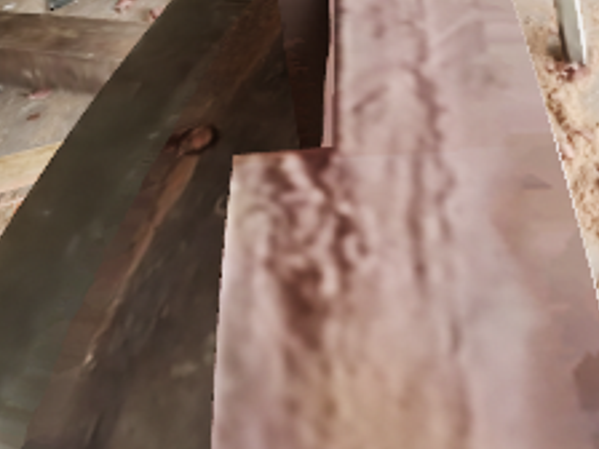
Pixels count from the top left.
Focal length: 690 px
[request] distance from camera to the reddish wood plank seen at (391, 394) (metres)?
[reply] 0.072 m
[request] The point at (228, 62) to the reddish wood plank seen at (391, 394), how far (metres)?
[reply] 0.338 m
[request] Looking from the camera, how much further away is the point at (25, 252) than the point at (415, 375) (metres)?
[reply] 0.250 m
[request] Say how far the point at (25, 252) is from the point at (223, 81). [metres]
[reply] 0.140 m
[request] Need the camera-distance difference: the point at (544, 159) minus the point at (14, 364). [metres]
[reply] -0.197 m
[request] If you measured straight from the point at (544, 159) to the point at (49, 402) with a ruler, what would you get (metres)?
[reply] 0.246 m
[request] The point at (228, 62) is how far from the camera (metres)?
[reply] 0.387 m
